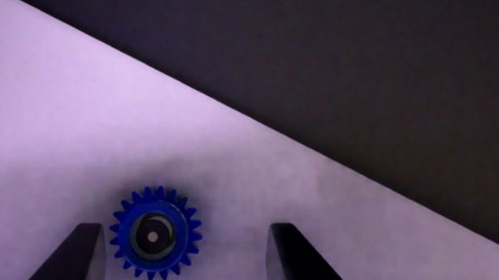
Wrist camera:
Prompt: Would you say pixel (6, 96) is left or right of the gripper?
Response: left

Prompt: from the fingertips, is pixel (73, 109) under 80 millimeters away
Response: yes

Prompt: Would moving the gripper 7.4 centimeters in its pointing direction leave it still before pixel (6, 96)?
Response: no

